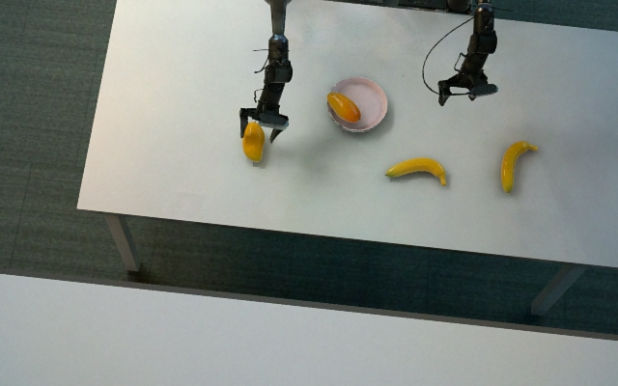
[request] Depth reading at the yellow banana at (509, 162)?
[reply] 3.20 m
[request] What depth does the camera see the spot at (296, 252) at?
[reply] 3.90 m
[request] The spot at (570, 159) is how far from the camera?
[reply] 3.25 m
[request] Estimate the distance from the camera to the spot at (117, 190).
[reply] 3.16 m
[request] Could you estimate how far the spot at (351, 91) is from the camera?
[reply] 3.30 m
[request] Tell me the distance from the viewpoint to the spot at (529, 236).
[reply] 3.16 m
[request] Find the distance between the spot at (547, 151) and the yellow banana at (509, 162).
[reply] 0.15 m
